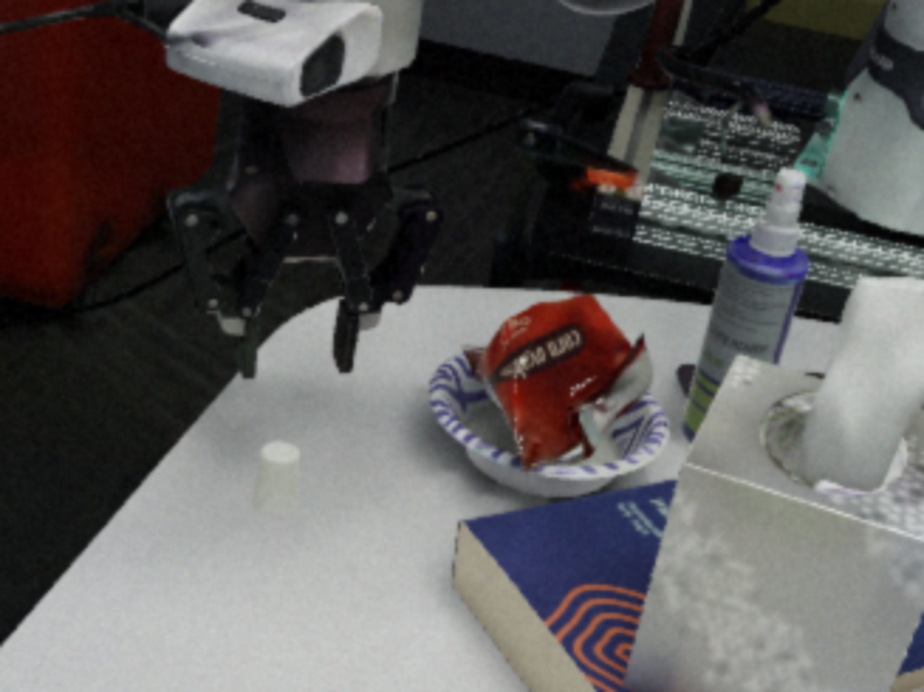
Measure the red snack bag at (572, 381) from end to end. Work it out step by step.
Real span ≈ 8.6 cm
Edges: (531, 308), (602, 434)
Span in pixels = √((602 − 531)² + (434 − 308)²) = 145 px
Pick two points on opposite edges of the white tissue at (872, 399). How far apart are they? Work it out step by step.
Real span ≈ 9.3 cm
Edges: (843, 488), (913, 277)
Span in pixels = √((913 − 843)² + (488 − 277)²) = 222 px
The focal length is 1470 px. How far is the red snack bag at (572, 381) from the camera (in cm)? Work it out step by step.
Depth = focal length × real span ÷ span in pixels = 1470 × 8.6 ÷ 145 = 87.2 cm
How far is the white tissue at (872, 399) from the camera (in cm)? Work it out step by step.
Depth = focal length × real span ÷ span in pixels = 1470 × 9.3 ÷ 222 = 61.6 cm
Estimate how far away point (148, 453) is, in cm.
218.8
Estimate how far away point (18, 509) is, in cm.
203.1
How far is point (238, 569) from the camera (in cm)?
79.1
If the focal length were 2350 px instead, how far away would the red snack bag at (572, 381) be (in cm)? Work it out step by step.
Depth = focal length × real span ÷ span in pixels = 2350 × 8.6 ÷ 145 = 139.4 cm
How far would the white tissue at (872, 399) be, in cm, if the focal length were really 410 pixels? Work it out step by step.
Depth = focal length × real span ÷ span in pixels = 410 × 9.3 ÷ 222 = 17.2 cm
